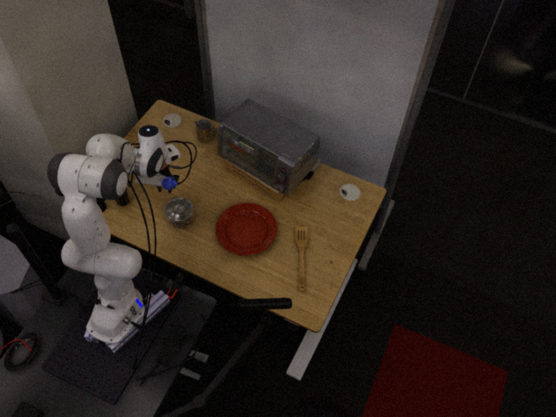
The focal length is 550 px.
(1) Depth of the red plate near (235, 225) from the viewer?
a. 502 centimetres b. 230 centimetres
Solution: b
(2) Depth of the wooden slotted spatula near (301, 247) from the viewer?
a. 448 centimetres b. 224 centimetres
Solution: b
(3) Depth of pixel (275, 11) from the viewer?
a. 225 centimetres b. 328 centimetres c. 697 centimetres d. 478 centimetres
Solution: a
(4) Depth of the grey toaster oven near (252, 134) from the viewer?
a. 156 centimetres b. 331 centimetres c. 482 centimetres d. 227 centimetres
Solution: d
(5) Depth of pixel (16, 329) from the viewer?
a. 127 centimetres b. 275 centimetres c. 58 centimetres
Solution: b
